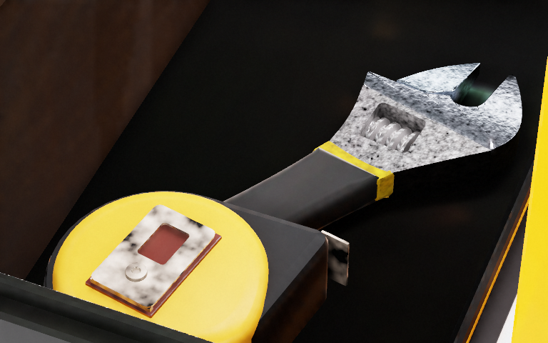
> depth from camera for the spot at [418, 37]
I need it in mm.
~622 millimetres.
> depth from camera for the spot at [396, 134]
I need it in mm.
~570 millimetres.
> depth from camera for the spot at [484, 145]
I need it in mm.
~565 millimetres.
